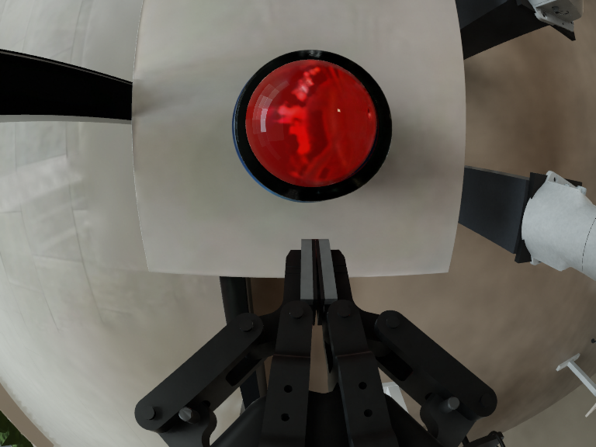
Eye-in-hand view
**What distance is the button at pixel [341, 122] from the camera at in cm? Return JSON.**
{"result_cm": 13.2}

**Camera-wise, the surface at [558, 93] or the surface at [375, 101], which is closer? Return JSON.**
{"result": "surface at [375, 101]"}

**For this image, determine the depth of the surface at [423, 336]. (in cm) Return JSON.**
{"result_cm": 8.2}

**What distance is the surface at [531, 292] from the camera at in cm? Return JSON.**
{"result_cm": 117.9}

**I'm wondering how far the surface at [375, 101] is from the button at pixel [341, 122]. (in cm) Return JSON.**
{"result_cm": 3.4}

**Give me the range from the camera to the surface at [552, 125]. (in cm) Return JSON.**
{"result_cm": 88.7}

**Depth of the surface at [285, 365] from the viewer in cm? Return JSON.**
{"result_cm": 7.2}

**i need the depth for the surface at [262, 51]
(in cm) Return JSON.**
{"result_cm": 22.4}

